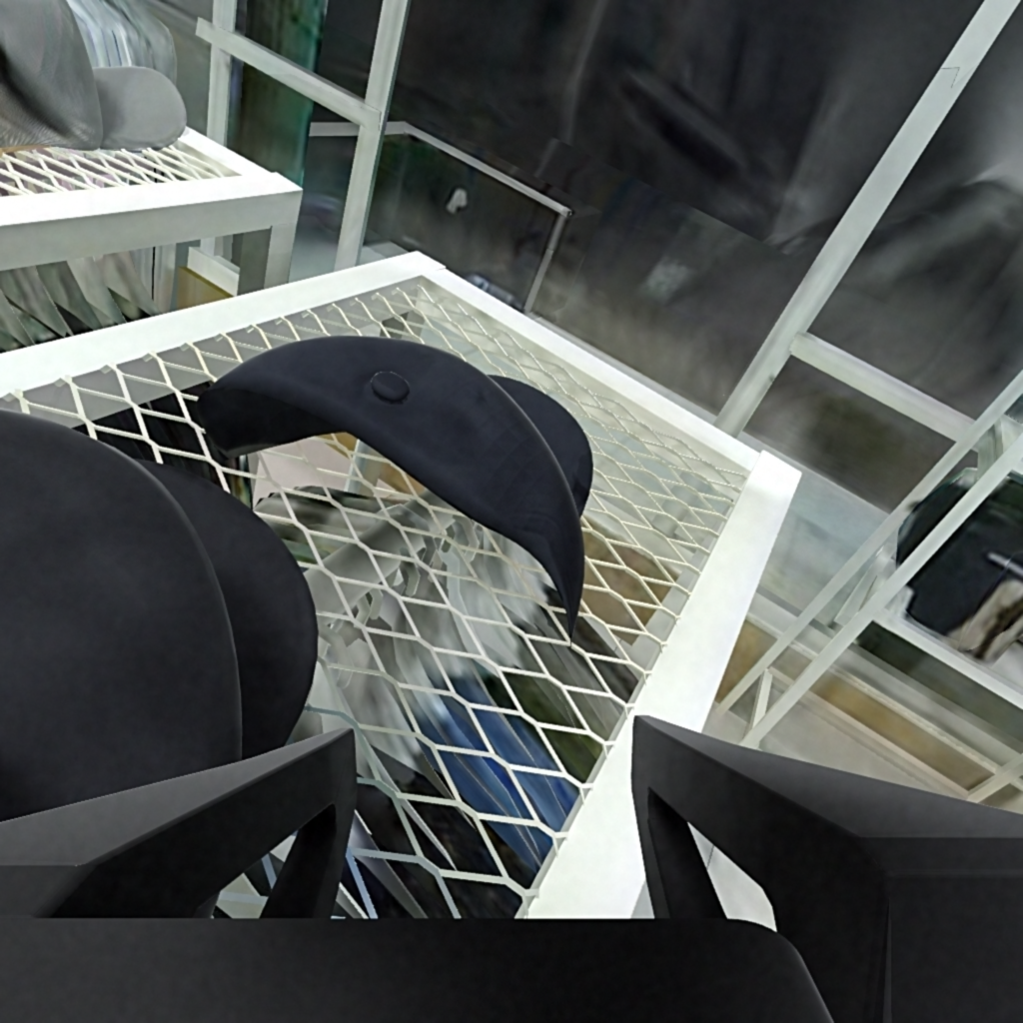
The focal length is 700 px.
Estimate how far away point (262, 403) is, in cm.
34.0
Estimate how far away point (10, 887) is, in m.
0.049
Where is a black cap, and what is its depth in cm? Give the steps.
Location: (404, 413)
Edges: (253, 355), (582, 533)
Size in pixels = √((582 - 253)² + (533 - 355)²) = 374 px
Actual size ≈ 16.3 cm
Depth = focal length · actual size / size in pixels = 700 · 16.3 / 374 = 30.5 cm
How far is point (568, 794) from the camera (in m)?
0.567
